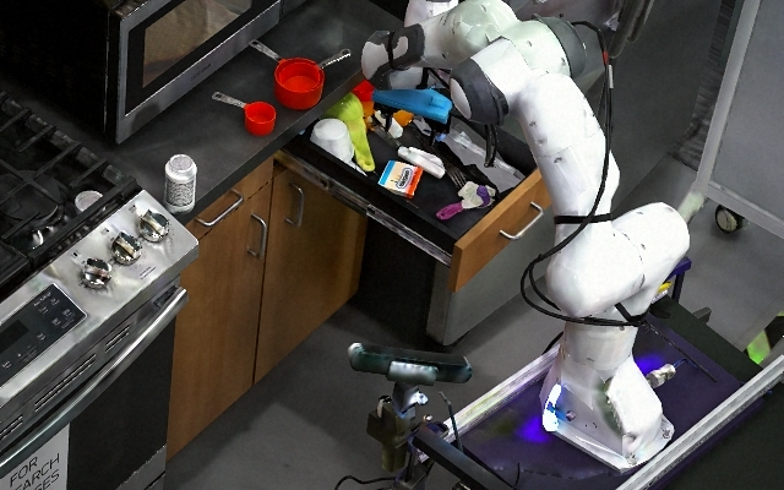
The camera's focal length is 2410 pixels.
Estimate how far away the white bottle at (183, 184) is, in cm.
409.7
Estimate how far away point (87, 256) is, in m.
3.901
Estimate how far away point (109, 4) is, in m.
3.960
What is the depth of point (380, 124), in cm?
444.0
